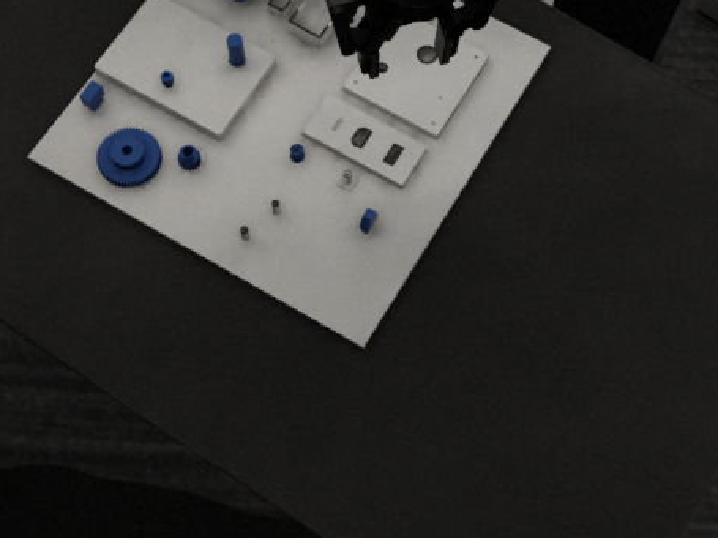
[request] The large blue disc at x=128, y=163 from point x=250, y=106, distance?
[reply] 13.7 centimetres.
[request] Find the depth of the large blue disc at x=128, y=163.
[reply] 111.1 centimetres.
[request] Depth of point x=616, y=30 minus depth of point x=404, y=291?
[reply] 29.0 centimetres.
